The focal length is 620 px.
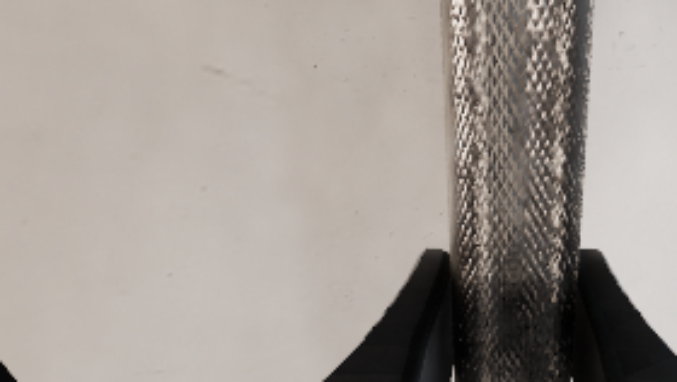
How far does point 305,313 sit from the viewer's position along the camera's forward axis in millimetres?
313

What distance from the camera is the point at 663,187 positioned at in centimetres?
38.2

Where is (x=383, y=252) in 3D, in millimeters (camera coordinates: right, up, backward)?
(24, -31, -319)

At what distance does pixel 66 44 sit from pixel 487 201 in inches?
7.69

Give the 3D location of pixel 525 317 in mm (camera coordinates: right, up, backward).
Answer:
(34, -23, -109)

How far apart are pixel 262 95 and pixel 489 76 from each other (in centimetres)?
19.3

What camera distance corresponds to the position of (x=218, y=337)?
302 mm

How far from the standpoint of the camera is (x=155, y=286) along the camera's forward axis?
286mm

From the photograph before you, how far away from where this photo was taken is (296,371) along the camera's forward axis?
0.321 m

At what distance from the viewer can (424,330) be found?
0.344 feet

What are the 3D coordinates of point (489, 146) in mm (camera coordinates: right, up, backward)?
(24, 7, -97)

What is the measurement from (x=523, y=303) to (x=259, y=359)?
0.727 ft

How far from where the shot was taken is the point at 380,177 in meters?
0.306

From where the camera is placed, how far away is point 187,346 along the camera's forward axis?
298mm

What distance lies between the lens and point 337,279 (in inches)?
12.36

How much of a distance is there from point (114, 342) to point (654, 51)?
31.8cm
